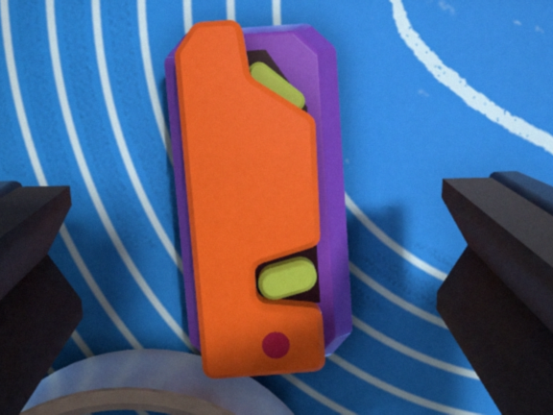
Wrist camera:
Operator: What depth would a depth sensor at the camera report for the spot at (529,266) (cm)? Roughly is fine. Answer in JSON.
Robot: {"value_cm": 7}
Operator: Tell me: the spot at (476,186) or the spot at (227,325), which is nearer the camera? Answer in JSON.
Robot: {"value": "spot at (476,186)"}
Operator: Check whether the distance from the camera to the spot at (227,308) exceeds 18 centimeters. Answer in JSON.
Robot: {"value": false}
Operator: Next: the spot at (205,335) or the spot at (483,291), which is closer to the camera? Answer in JSON.
Robot: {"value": "spot at (483,291)"}
Operator: Report the depth value at the spot at (313,158). (in cm) Roughly is fine. Answer in JSON.
Robot: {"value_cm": 12}
Operator: From the spot at (529,266), how far is the spot at (227,325) (cm)? Roughly is fine. Answer in JSON.
Robot: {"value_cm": 7}
Operator: What's the 3D distance the spot at (483,291) to the spot at (313,158) (cm)? Roughly is fine. Answer in JSON.
Robot: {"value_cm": 4}
